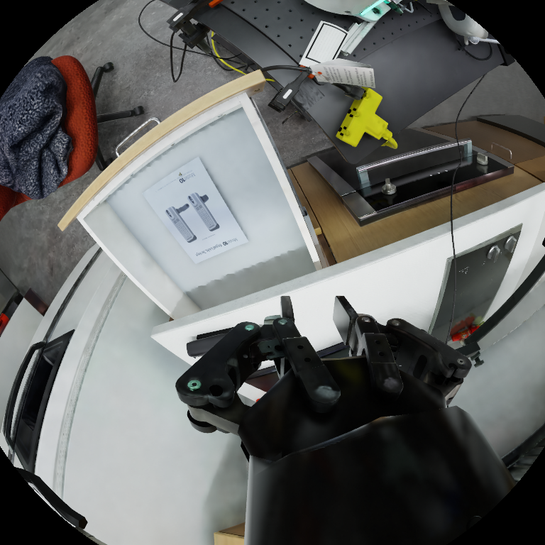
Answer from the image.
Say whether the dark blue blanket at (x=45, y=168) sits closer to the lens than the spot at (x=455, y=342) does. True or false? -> true
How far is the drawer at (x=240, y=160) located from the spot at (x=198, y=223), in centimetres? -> 16.6 centimetres
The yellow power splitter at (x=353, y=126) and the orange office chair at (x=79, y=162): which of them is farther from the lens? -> the orange office chair
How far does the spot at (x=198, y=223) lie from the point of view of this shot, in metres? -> 0.460 metres
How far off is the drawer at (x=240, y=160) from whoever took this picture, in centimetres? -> 38.1 centimetres
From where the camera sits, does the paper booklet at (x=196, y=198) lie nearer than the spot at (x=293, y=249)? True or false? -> true
